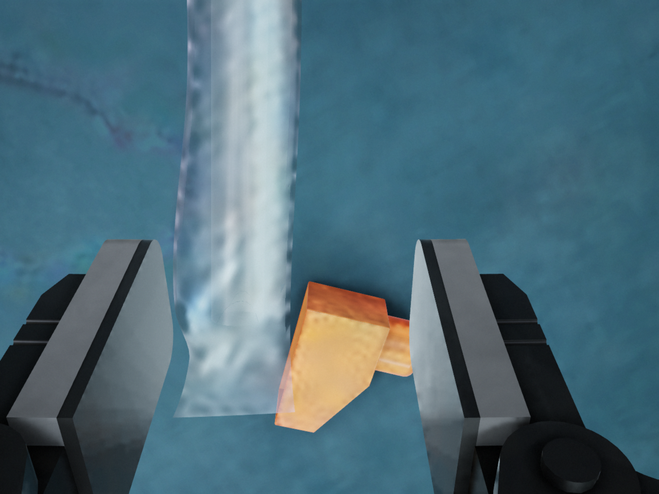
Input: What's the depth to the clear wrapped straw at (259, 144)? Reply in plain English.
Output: The clear wrapped straw at (259, 144) is at a depth of 136 mm.
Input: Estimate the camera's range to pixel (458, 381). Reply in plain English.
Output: The depth of pixel (458, 381) is 73 mm.
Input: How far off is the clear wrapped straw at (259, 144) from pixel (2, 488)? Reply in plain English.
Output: The straight-line distance between pixel (2, 488) and the clear wrapped straw at (259, 144) is 87 mm.
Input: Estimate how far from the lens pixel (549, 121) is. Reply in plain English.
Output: The camera is separated from pixel (549, 121) by 306 mm.
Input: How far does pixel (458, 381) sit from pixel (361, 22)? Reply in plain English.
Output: Pixel (361, 22) and pixel (458, 381) sit about 243 mm from each other.
